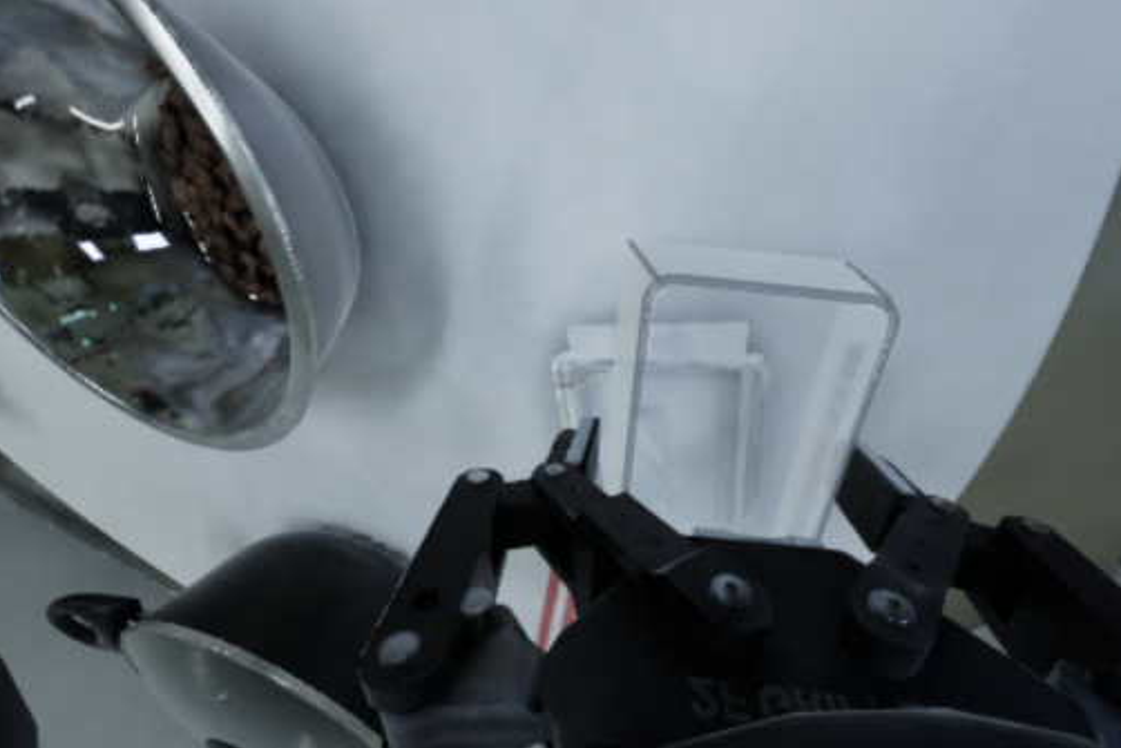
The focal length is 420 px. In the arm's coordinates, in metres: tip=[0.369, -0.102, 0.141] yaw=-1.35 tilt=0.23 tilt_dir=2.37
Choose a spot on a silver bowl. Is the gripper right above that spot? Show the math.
Silver bowl: at (25, 56)
Spot straight below the gripper: (716, 389)
Error right in the picture: about -0.297 m
Error up in the picture: about 0.110 m
Picture right, in the arm's axes = (cos(yaw), sin(yaw)) = (cos(-1.35), sin(-1.35)) = (0.219, -0.976)
Picture up, in the arm's axes = (-sin(yaw), cos(yaw)) = (0.976, 0.219)
Move = error right * picture right + error up * picture up = -0.297 * (0.219, -0.976) + 0.110 * (0.976, 0.219) = (0.042, 0.314) m
Target = tip + move = (0.369, -0.102) + (0.042, 0.314) = (0.411, 0.212) m
Distance to move = sqrt(0.042^2 + 0.314^2) = 0.317 m
Lined up (within 0.02 m)? 0.317 >= 0.02, so no
